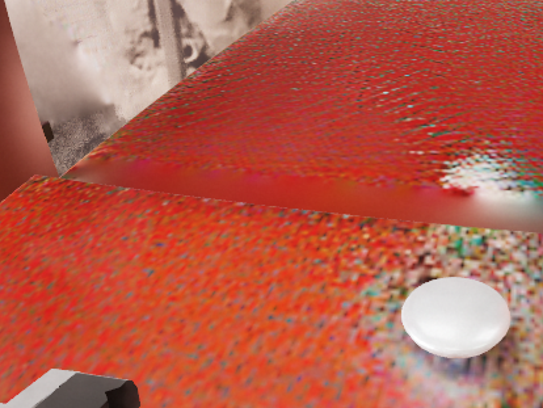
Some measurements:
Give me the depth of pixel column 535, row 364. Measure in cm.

Depth: 14.2 centimetres.

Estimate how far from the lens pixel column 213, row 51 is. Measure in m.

Close to 0.937 metres.

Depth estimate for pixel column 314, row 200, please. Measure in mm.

It's roughly 257 millimetres from the lens.

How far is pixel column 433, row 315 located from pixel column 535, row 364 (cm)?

3.2 centimetres or so.

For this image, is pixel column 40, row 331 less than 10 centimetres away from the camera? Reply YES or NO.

NO.

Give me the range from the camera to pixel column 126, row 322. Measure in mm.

Approximately 177 millimetres.

